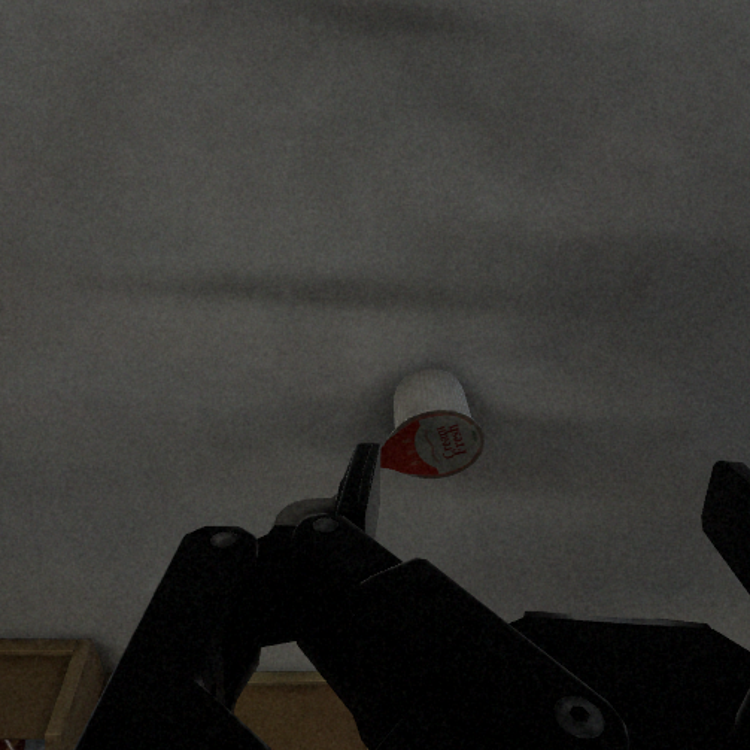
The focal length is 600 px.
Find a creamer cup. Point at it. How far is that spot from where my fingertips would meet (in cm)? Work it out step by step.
Where the fingertips would meet: pixel (535, 464), depth ≈ 16.9 cm
Creamer cup: pixel (449, 437), depth ≈ 21.3 cm
Ahead = object depth − fingertip depth = 21.3 − 16.9 = 4.4 cm
Right of the fingertips ≈ -2.1 cm
Down from the fingertips ≈ -0.4 cm
Total distance = √(ahead² + right² + down²) = √(4.4² + (-2.1)² + (-0.4)²) = 4.9 cm
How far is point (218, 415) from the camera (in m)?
0.236
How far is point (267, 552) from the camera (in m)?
0.112
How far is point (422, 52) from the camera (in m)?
0.160
